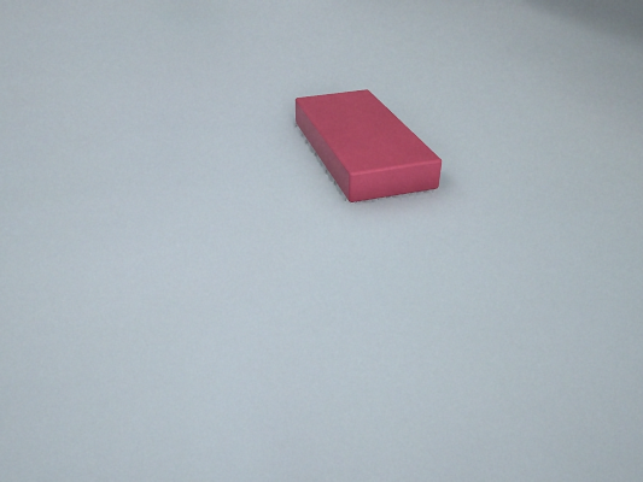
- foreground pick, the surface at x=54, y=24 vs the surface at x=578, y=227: the surface at x=578, y=227
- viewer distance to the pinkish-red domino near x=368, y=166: 4.8 inches
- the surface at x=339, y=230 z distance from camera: 4.6 inches
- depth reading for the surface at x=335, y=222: 4.7 inches
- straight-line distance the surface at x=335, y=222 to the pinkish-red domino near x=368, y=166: 0.5 inches
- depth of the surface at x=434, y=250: 4.3 inches
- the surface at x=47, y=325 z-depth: 3.7 inches
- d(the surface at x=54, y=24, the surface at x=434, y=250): 8.2 inches
